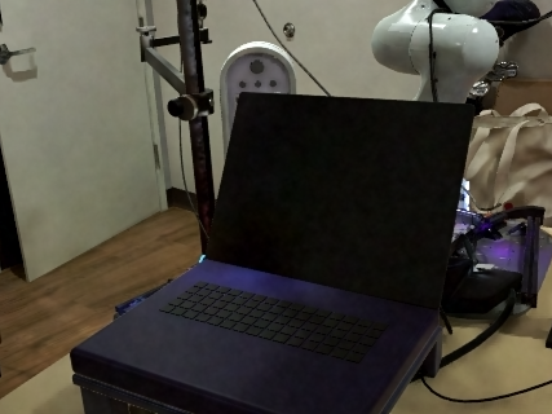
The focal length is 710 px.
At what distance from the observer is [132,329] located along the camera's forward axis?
87.9 centimetres

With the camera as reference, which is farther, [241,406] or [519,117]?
[519,117]

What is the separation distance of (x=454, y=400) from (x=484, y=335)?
0.541 feet

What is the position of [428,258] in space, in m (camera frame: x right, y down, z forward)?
(0.196, 0.066, 0.906)

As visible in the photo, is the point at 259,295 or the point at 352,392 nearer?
the point at 352,392

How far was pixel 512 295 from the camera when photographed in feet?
3.57

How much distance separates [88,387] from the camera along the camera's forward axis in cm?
84.3

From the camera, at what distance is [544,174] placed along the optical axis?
200.3 centimetres

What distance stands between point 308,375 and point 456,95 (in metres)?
0.65

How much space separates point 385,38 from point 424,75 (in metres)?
0.11

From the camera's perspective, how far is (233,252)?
104.5 cm

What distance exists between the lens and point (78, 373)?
33.26 inches

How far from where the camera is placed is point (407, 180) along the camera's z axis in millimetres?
938

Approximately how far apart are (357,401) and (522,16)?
1706 mm

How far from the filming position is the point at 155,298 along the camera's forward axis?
954mm

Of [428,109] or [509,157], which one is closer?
[428,109]

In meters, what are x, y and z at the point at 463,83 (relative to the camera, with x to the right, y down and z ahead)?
(0.317, -0.209, 1.192)

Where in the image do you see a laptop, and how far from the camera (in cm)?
(309,228), 99.3 cm
